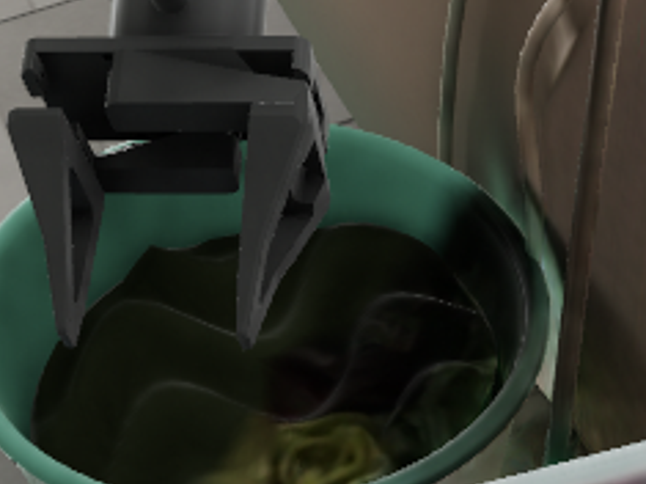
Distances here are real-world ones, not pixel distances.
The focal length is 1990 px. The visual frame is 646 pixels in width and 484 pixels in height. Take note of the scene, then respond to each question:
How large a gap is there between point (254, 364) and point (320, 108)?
1240 millimetres

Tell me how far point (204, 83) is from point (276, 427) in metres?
1.19

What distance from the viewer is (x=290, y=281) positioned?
6.811 feet

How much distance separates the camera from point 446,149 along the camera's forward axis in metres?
2.07

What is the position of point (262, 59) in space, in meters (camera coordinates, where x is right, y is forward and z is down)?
(-0.021, 0.693, -0.063)

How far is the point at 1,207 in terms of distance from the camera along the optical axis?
238.6 centimetres

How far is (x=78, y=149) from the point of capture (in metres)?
0.71

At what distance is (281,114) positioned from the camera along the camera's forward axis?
2.211 ft

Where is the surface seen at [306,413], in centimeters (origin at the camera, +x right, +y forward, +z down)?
(-1.6, 189.1, 16.4)

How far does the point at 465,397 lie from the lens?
1839 mm

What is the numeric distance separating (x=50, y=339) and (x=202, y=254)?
0.18 meters

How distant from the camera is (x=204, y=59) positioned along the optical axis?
69.0cm

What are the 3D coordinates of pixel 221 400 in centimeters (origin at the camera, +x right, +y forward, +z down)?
(-9.9, 192.4, 15.3)

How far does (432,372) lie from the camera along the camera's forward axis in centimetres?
185.5

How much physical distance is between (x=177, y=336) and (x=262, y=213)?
53.01 inches

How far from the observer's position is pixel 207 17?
2.312 feet

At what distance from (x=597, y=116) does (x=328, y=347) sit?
0.59 meters
